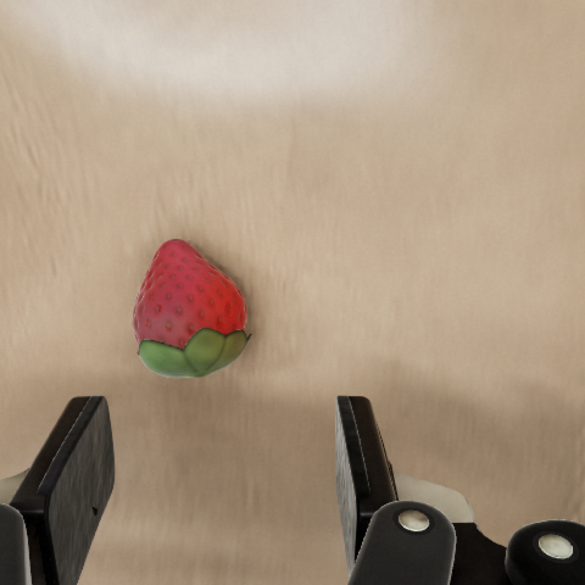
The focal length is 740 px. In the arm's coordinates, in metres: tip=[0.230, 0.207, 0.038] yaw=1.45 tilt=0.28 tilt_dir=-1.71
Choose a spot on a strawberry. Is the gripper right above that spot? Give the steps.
Strawberry: at (211, 321)
Spot straight below the gripper: (300, 320)
Error right in the picture ≈ -0.017 m
Error up in the picture ≈ 0.007 m
Picture right, in the arm's axes = (cos(yaw), sin(yaw)) = (cos(1.45), sin(1.45)) = (0.121, 0.993)
Picture up, in the arm's axes = (-sin(yaw), cos(yaw)) = (-0.993, 0.121)
Move = error right * picture right + error up * picture up = -0.017 * (0.121, 0.993) + 0.007 * (-0.993, 0.121) = (-0.009, -0.016) m
Goal = tip + move = (0.230, 0.207) + (-0.009, -0.016) = (0.221, 0.191) m
Distance to move = sqrt((-0.009)^2 + (-0.016)^2) = 0.018 m
Lined up (within 0.02 m)? 0.018 < 0.02, so yes
